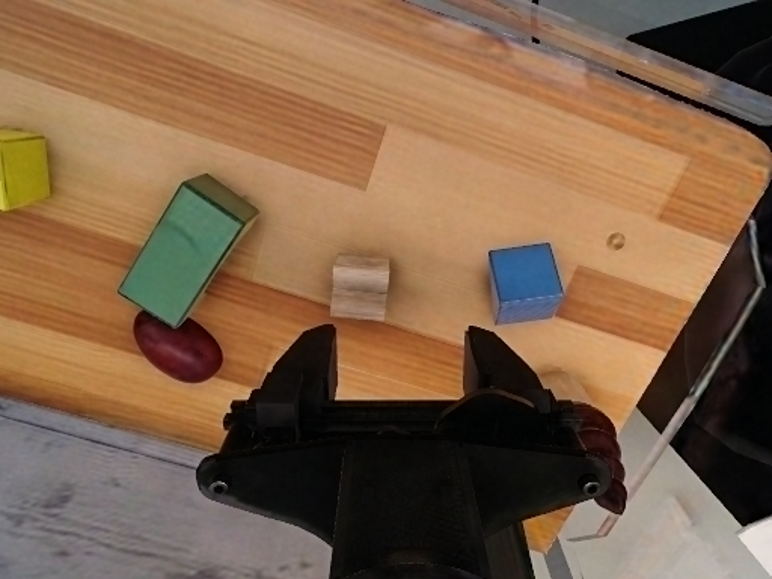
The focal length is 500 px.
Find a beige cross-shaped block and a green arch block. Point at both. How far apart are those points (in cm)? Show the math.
Beige cross-shaped block: pixel (365, 281), depth ≈ 21.9 cm
Green arch block: pixel (220, 211), depth ≈ 20.4 cm
Offset in the image plane ≈ 6.5 cm
Depth offset = 21.9 - 20.4 = 1.5 cm
Total distance = √(offset in the image plane² + depth offset²) = √(6.5² + 1.5²) = 6.7 cm
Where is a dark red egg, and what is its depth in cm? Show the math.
Location: (168, 349)
Opposite edges: (136, 315), (215, 374)
Size in the image = √((215 - 136)² + (374 - 315)²) = 99 px
Actual size ≈ 4.8 cm
Distance from the camera = focal length × actual size / size in the image = 500 × 4.8 / 99 = 24.2 cm
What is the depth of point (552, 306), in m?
0.235
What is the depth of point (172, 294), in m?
0.217
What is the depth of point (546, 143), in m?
0.222
